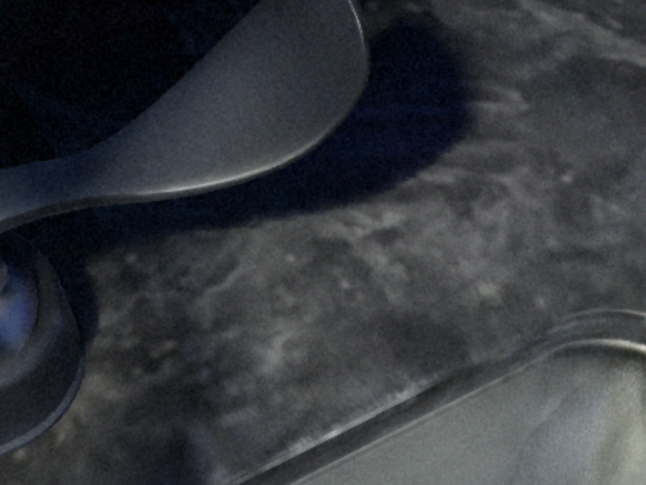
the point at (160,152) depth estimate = 55.5 centimeters
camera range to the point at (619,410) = 63.8 centimeters
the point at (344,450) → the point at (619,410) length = 8.7 centimeters
